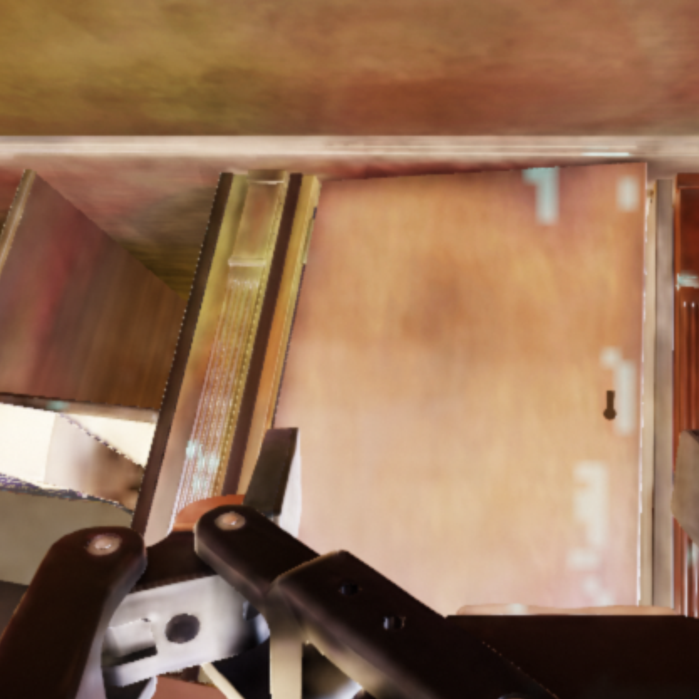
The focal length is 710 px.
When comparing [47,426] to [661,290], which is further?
[47,426]

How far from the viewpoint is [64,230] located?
16.49 inches

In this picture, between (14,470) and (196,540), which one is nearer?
(196,540)

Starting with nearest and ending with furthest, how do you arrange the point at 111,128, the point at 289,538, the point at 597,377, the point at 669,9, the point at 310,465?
the point at 289,538, the point at 669,9, the point at 597,377, the point at 310,465, the point at 111,128

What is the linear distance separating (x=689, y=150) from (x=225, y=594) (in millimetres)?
260

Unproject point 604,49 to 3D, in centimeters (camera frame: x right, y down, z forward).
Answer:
(9.0, -10.6, 24.3)

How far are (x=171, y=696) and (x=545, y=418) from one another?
17.5 cm

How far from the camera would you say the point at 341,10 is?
246 mm

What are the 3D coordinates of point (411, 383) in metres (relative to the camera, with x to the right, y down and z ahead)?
(0.026, 0.014, 0.295)

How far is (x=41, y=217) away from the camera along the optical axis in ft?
1.310

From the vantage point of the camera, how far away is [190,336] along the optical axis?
0.331 metres

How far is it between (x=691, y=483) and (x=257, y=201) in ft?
0.815

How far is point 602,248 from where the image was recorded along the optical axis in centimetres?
28.4

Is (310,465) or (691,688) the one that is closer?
(691,688)

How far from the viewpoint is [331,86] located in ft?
0.942

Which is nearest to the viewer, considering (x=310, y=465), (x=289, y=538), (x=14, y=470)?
(x=289, y=538)

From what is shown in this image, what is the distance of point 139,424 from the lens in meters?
0.332

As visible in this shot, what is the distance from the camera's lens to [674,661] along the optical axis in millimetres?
88

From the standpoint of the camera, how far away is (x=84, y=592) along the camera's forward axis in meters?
0.098

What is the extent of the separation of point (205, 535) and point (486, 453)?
180 millimetres

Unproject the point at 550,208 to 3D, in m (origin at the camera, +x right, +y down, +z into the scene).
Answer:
(0.086, -0.060, 0.299)

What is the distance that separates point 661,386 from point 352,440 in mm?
125

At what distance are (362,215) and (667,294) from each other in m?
0.139
